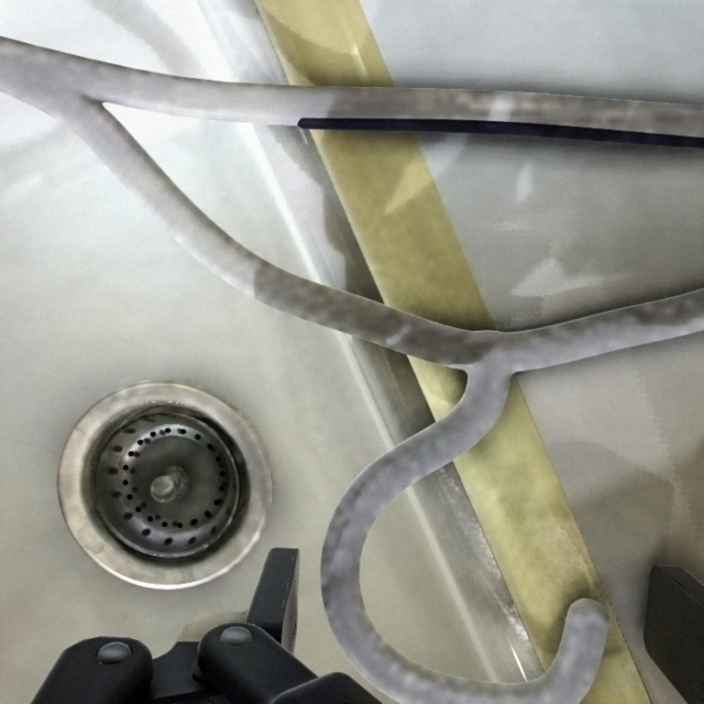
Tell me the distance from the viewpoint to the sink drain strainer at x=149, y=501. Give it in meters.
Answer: 0.361
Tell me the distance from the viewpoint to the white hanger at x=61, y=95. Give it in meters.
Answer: 0.136
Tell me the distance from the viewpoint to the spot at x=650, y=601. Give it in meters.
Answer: 0.151
